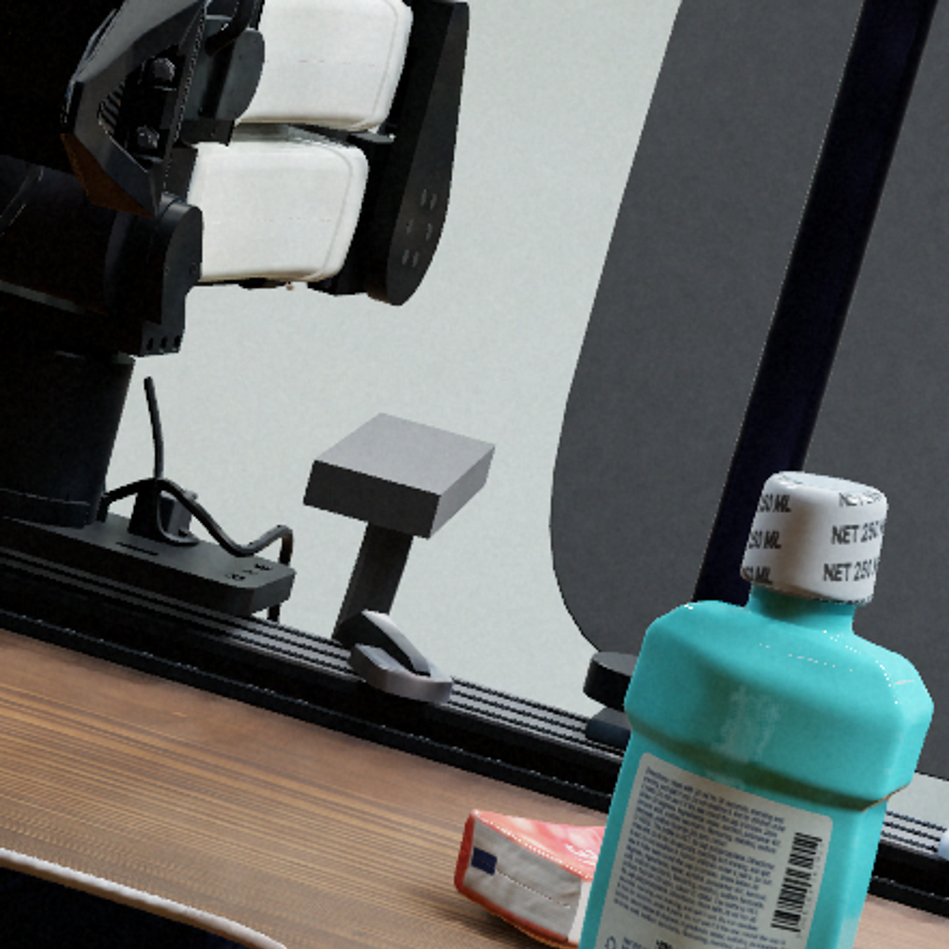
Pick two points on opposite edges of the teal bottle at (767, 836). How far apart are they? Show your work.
True span ≈ 6.8 cm
Edge pixels: (613, 797), (873, 863)
Span in pixels = √((873 - 613)² + (863 - 797)²) = 268 px
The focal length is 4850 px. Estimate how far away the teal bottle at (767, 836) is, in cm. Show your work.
Distance from the camera = focal length · true span / span in pixels = 4850 · 6.8 / 268 = 123.1 cm
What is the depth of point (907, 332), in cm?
291.5
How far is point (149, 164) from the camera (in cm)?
146.8
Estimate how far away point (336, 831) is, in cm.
149.2
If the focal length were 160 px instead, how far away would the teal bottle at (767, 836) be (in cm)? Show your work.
Distance from the camera = focal length · true span / span in pixels = 160 · 6.8 / 268 = 4.1 cm
